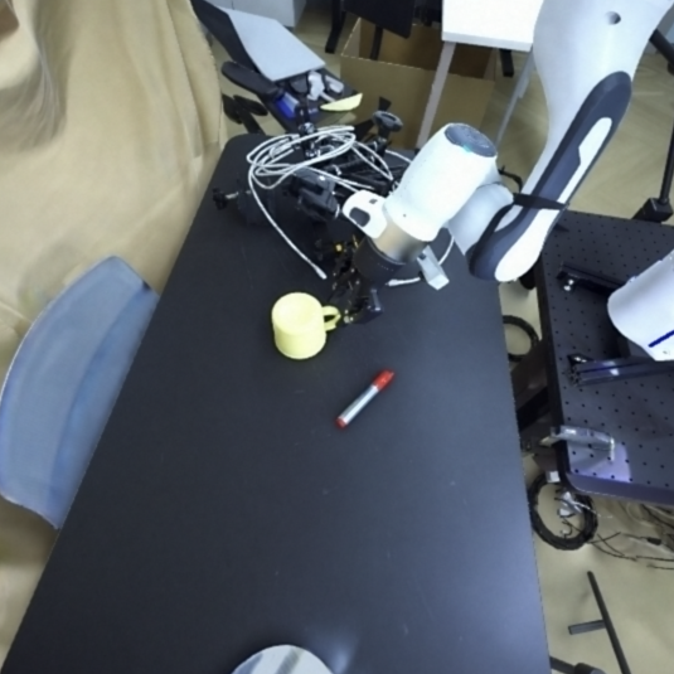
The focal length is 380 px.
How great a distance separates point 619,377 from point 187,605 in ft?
2.59

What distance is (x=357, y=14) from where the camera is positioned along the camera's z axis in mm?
1800

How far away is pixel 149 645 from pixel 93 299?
57.1 centimetres

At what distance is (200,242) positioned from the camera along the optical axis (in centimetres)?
85.8

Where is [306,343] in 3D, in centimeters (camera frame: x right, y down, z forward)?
(-5.2, 1.1, 67.6)

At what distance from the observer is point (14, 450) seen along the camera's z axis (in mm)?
591

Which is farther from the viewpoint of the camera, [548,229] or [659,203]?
[659,203]

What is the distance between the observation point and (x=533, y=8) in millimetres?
1581

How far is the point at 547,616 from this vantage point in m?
1.10

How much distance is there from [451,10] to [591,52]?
159.5 centimetres

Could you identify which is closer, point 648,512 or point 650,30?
point 650,30

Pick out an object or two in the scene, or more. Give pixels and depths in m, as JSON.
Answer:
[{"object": "yellow mug", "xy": [291, 338], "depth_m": 0.659}]

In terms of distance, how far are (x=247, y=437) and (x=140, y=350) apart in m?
0.26

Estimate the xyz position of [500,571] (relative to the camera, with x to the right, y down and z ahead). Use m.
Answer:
(0.237, 0.339, 0.542)

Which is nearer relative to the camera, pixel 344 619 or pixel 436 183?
pixel 436 183

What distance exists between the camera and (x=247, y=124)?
1783 mm

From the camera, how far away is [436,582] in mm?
535

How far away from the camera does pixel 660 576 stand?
3.765ft
